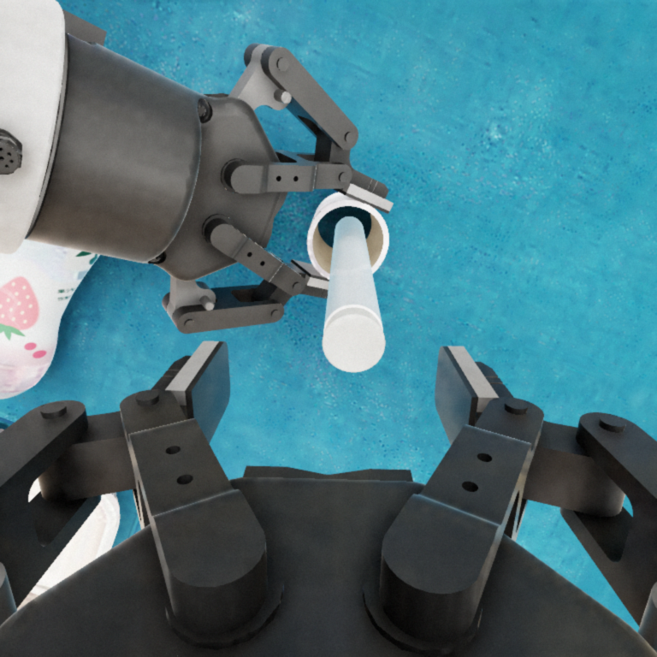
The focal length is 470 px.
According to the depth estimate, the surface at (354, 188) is 24.5 centimeters from the camera.
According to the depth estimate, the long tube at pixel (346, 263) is 21.2 centimeters from the camera.
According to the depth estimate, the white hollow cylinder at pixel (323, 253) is 30.7 centimeters from the camera.
